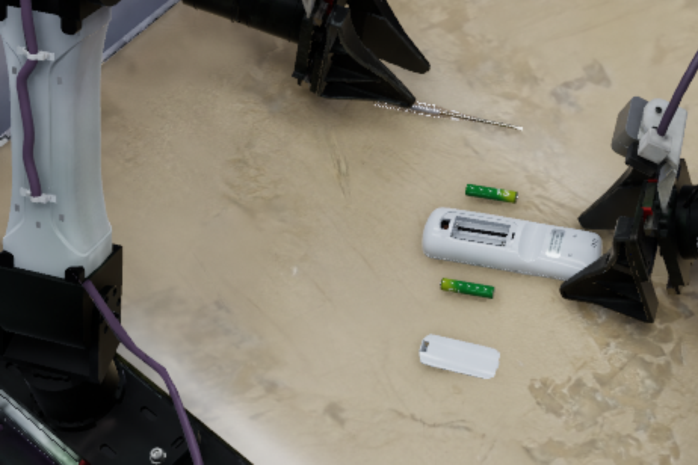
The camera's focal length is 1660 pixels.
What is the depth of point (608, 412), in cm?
125.9
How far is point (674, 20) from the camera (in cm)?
148.7
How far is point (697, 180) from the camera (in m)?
1.382
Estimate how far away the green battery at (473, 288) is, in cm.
132.8
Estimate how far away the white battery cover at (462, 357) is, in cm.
130.7
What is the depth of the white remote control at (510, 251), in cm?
137.8
